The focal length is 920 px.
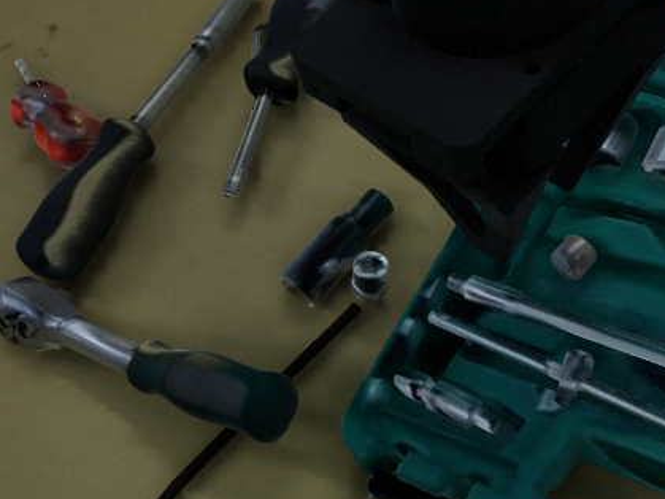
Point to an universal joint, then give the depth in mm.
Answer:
(408, 383), 319 mm

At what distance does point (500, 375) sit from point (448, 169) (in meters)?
0.112

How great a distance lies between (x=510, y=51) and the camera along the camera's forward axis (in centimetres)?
23.1

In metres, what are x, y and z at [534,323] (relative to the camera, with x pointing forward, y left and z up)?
(0.325, -0.073, -0.027)

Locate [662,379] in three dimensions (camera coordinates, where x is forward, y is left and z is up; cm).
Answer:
(31.0, -11.6, -4.6)

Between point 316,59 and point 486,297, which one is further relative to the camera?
point 486,297

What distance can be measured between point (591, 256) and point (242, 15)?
0.234 metres

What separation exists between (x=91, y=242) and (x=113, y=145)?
0.046m

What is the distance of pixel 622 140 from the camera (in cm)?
35.8

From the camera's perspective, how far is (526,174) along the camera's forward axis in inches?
9.65

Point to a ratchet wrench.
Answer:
(211, 385)

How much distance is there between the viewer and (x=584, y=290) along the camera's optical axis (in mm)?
338

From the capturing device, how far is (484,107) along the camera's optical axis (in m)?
0.223

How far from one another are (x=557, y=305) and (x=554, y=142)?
110 mm

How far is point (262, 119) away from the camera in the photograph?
0.422 meters

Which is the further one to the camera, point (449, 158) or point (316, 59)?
point (316, 59)

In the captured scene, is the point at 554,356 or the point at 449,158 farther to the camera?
the point at 554,356

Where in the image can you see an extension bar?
[475,286]

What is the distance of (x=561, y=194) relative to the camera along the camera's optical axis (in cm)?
36.0

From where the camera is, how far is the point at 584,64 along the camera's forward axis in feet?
0.782
